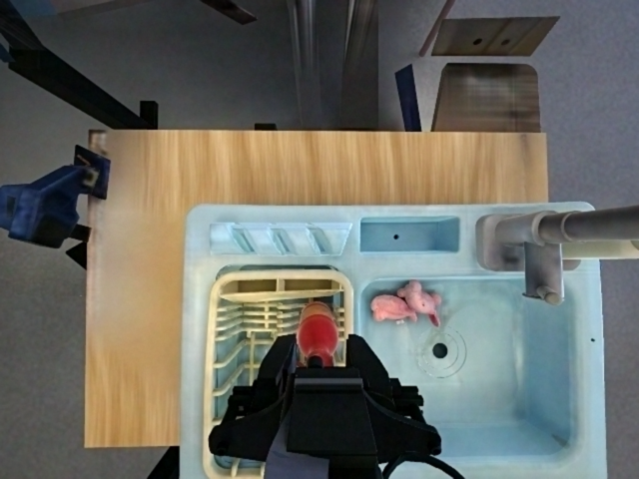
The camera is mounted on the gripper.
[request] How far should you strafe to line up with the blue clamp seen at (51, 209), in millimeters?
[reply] left: 272mm
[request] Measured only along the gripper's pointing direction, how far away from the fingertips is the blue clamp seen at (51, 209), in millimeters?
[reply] 95mm
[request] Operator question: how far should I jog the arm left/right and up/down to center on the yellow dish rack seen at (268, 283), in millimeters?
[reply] left: 55mm; up: 17mm
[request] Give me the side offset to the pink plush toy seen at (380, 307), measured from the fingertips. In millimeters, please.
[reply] right: 67mm
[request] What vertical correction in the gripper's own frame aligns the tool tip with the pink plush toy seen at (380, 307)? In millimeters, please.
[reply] down: 13mm
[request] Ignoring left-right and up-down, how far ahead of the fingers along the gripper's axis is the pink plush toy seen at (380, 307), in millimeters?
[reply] 98mm
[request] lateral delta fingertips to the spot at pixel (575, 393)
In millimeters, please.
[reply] right: 241mm
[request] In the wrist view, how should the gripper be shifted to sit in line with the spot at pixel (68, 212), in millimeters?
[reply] left: 272mm; up: 91mm
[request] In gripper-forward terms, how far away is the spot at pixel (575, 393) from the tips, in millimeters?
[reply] 48mm
